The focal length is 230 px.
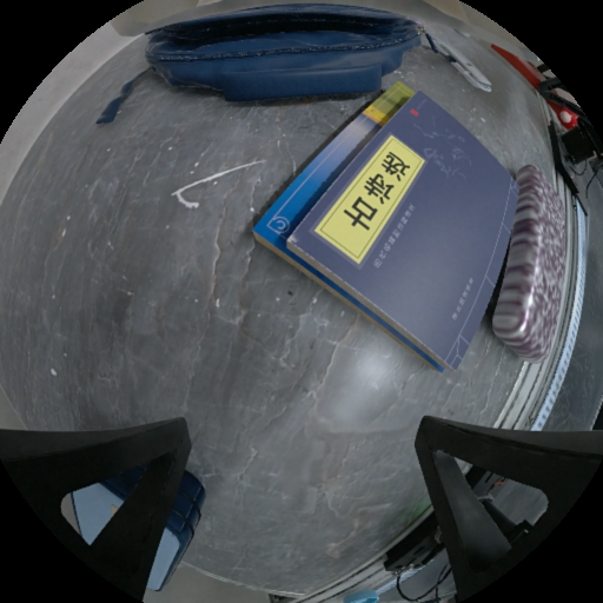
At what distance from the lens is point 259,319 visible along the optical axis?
0.453 feet

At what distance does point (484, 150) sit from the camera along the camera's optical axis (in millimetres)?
126

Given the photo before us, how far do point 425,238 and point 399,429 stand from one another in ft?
0.429

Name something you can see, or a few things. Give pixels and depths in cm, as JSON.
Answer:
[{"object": "dark blue book", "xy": [443, 231], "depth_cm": 11.9}, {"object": "mottled purple-white box", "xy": [511, 319], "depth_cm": 12.2}]

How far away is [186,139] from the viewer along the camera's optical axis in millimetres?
137

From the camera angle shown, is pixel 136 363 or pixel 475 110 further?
pixel 475 110

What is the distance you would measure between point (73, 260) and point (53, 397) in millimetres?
138

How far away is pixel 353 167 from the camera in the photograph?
115 mm

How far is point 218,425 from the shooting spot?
134 mm

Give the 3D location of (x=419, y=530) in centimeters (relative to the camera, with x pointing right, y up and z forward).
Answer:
(12.5, -24.3, 13.9)

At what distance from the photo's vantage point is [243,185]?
0.458ft

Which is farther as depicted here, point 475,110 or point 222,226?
point 475,110

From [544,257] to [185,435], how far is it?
26.5cm

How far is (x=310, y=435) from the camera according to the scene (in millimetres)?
138

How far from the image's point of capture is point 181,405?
0.436ft

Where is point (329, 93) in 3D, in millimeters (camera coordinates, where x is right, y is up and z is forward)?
(21, 160, 130)

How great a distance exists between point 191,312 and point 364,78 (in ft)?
0.717
